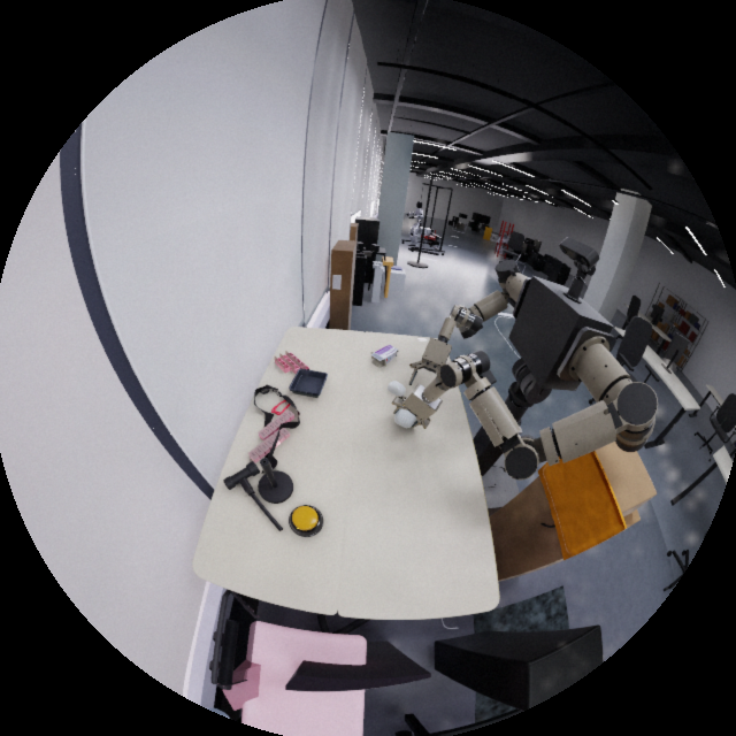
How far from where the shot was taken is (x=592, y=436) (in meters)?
0.38

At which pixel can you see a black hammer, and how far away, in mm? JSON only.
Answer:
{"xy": [239, 476], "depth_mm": 588}

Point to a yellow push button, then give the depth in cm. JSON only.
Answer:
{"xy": [303, 514], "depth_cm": 53.5}

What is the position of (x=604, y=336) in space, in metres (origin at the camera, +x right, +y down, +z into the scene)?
(0.656, -0.088, 0.507)

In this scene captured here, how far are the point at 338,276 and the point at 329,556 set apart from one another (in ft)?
6.02

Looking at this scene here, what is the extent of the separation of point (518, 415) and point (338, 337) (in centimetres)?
85.1

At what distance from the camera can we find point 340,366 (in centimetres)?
102.7

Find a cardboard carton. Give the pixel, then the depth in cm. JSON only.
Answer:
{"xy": [513, 537], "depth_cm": 72.3}

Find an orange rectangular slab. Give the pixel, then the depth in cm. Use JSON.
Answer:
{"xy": [585, 500], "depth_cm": 43.4}

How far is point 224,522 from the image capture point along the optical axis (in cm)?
50.6

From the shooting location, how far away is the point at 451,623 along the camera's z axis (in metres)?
0.80

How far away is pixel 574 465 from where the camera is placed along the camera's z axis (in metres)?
0.52

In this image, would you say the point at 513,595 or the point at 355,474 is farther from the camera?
the point at 513,595

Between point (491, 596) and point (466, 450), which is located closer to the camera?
point (491, 596)

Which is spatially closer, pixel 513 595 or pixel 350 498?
pixel 350 498

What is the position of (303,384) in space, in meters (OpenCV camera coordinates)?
(-0.234, 0.060, 0.916)

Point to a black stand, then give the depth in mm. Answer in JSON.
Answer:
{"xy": [281, 482], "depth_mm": 614}

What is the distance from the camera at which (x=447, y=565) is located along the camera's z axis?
482mm

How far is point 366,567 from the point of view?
47.5cm

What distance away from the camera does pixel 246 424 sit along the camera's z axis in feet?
2.48

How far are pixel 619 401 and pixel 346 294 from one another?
1.91 meters

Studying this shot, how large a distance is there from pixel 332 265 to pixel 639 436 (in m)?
1.99
